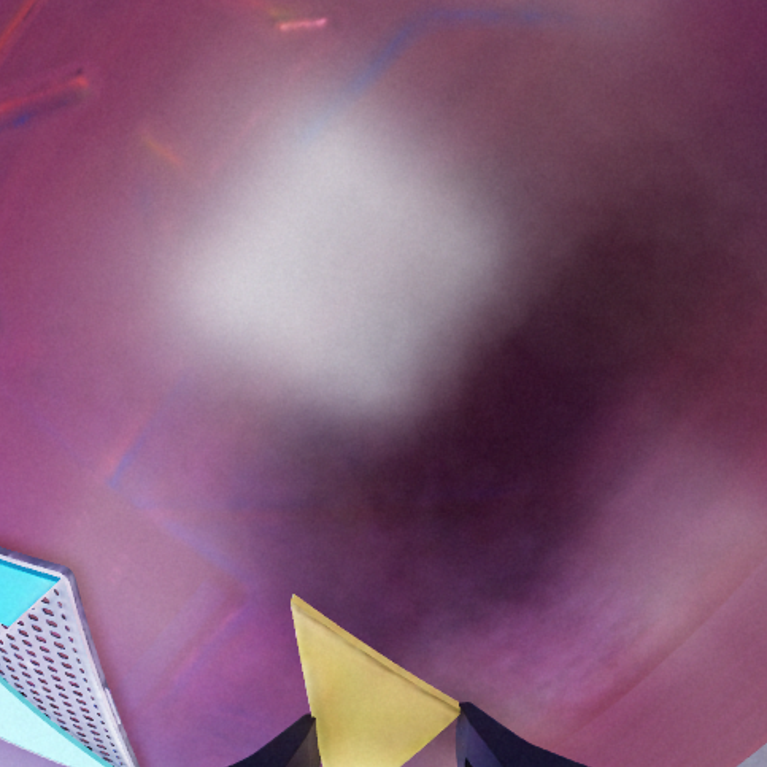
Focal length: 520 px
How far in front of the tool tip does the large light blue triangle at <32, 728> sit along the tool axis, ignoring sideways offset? 2.6 inches
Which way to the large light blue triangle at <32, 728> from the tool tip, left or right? left
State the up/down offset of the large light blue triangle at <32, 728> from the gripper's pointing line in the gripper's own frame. down by 3.5 inches
